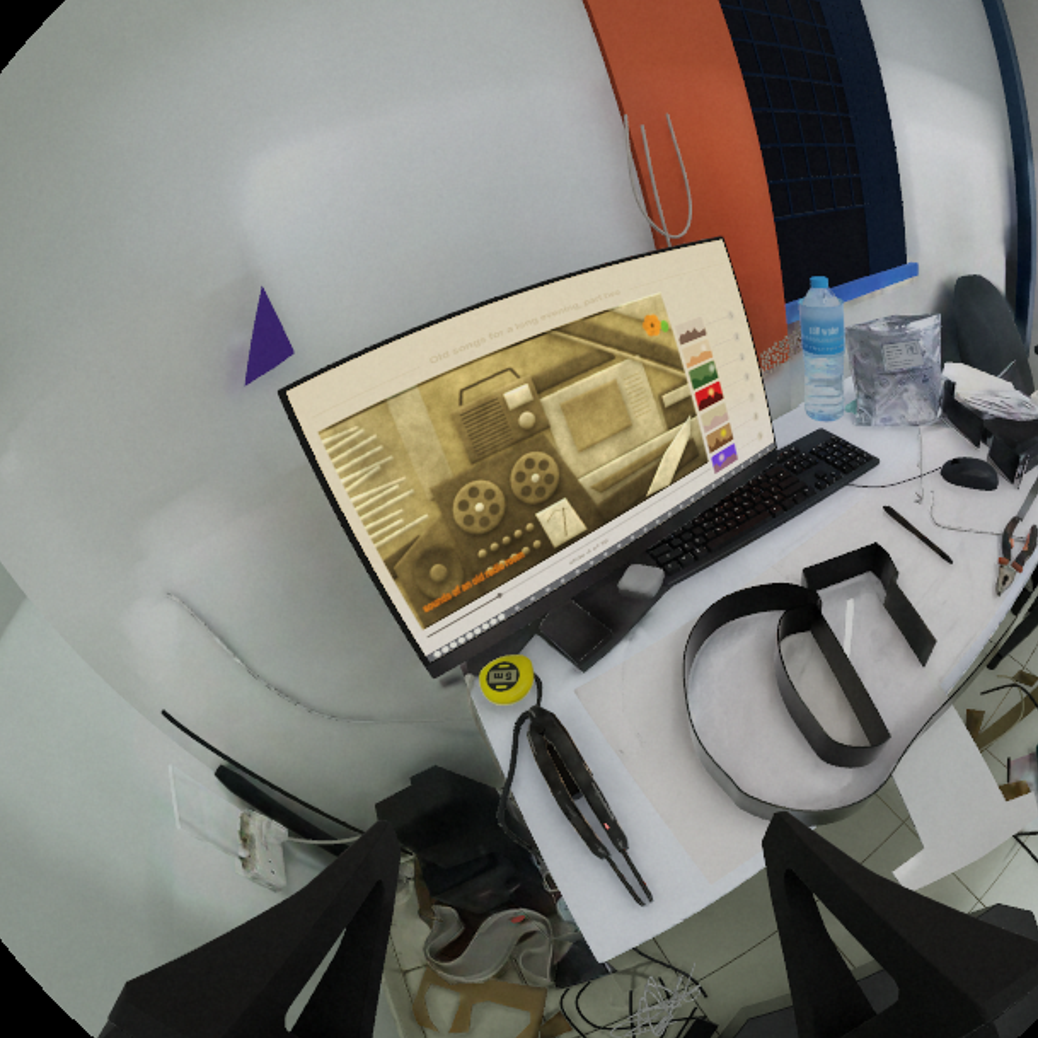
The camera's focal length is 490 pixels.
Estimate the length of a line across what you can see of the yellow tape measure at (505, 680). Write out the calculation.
Real span ≈ 7.3 cm
Edge pixels: (479, 680), (541, 680)
Apparent span = 541 - 479 = 62 px
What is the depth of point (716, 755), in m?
0.418
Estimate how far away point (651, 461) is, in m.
0.526
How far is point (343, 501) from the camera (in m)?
0.390
